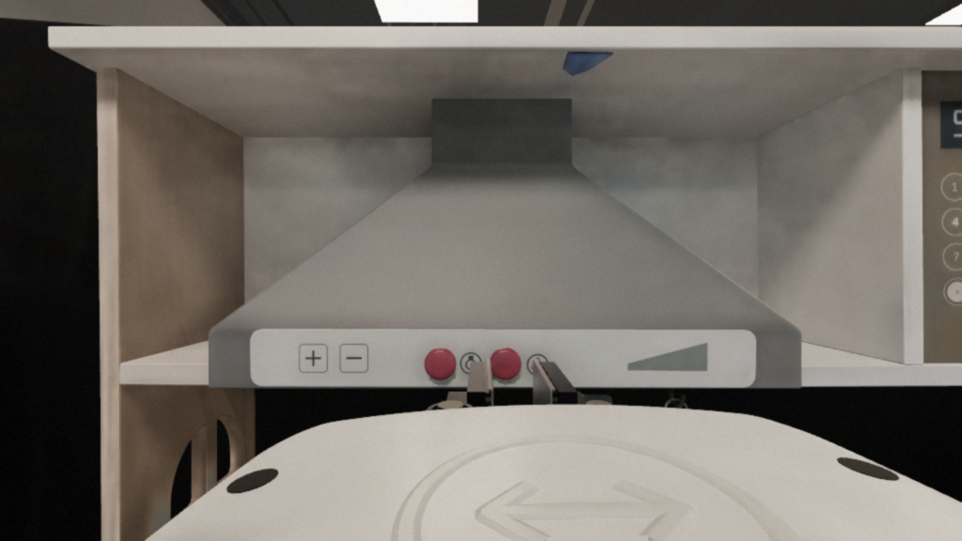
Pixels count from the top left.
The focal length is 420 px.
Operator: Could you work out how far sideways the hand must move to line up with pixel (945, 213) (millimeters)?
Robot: Right 189 millimetres
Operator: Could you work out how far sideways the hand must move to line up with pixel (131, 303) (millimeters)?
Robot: Left 166 millimetres
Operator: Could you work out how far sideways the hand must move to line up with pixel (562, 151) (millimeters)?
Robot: Right 30 millimetres
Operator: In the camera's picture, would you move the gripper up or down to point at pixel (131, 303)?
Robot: Up
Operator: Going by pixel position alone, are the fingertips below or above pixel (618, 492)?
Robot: Above
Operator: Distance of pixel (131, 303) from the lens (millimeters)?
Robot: Roughly 186 millimetres
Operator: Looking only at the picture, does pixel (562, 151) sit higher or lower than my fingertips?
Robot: Higher
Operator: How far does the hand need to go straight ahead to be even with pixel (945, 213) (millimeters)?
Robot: Roughly 29 millimetres
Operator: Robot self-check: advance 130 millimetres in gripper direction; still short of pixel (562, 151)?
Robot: No
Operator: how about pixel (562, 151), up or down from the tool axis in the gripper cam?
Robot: Up
